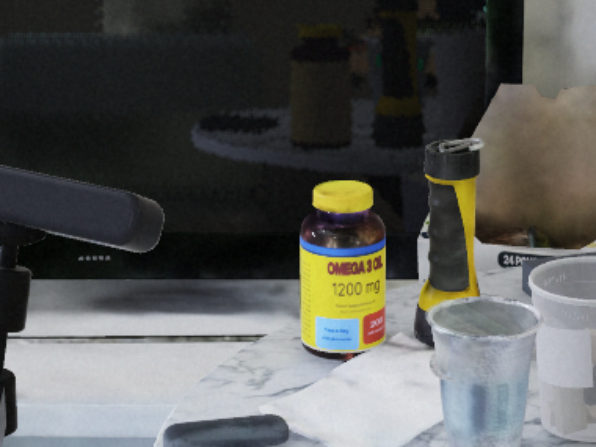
Could you tell me how long the yellow capped jar seen at (356, 300) is in the real world?
A. 0.05 m B. 0.08 m C. 0.14 m D. 0.03 m
Answer: C
How far from the yellow capped jar seen at (356, 300) is the dark grey rounded bar seen at (251, 436)?
A. 0.45 m B. 0.23 m
Answer: B
Width of the yellow capped jar seen at (356, 300) please.
A. 0.05 m B. 0.08 m
Answer: B
What is the distance between the camera and the dark grey rounded bar?
A. 2.30 m B. 1.16 m C. 9.05 m D. 4.56 m
Answer: A
